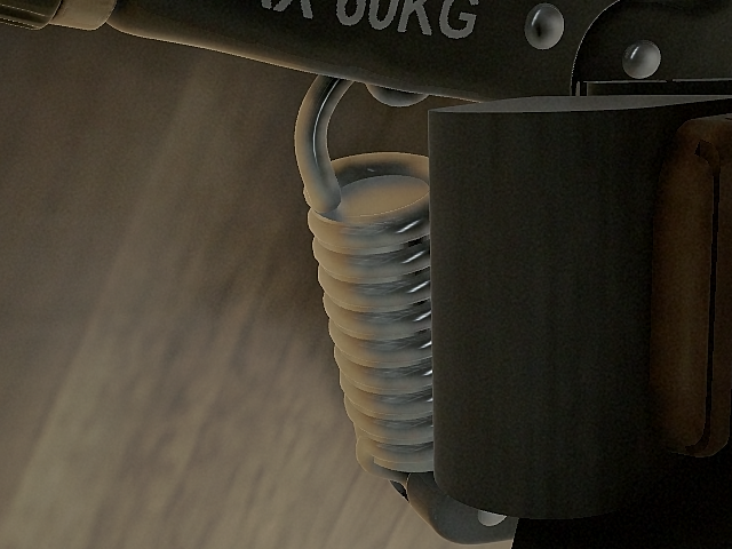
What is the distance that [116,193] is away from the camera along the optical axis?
12.2 cm

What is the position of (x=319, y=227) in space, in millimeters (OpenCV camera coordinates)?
(-4, -5, 97)

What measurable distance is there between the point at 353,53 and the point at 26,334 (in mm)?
62

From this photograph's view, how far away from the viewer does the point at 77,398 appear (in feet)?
0.421

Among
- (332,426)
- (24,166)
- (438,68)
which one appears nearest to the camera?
(438,68)

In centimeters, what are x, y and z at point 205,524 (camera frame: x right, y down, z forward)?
(-2.2, 3.5, 14.2)

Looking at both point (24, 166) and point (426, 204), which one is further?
point (24, 166)

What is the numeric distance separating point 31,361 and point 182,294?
2.0 centimetres

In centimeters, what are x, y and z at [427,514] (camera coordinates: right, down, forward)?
(0.6, 2.5, 10.7)

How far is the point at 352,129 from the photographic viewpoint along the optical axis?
0.433 feet

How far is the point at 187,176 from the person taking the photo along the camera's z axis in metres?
0.125

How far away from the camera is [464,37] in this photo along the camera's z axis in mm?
87

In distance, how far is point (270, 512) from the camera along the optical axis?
14.5 cm

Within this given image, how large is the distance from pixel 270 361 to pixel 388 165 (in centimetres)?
4.4

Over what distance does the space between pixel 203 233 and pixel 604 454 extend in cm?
8.7

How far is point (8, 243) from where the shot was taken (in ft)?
0.391

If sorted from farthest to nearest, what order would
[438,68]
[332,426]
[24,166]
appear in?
1. [332,426]
2. [24,166]
3. [438,68]

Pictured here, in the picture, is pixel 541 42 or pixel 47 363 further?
pixel 47 363

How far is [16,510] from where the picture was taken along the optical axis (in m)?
0.130

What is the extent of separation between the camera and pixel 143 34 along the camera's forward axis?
80 mm

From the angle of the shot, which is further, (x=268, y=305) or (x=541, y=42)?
(x=268, y=305)

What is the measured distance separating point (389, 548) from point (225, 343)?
0.045m
